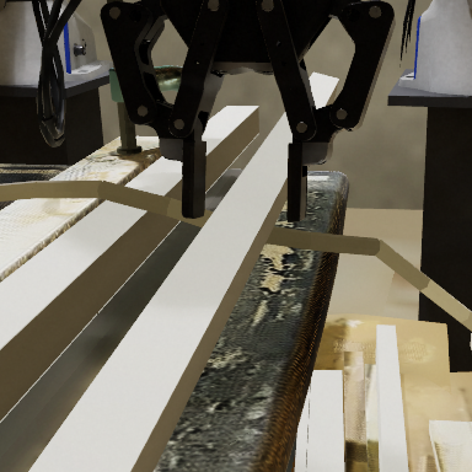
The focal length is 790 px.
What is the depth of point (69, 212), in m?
0.456
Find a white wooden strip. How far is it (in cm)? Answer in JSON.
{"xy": [397, 454], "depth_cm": 56.9}
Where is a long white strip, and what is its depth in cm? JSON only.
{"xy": [172, 342], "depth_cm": 26.0}
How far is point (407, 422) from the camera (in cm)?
69.7
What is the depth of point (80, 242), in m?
0.378
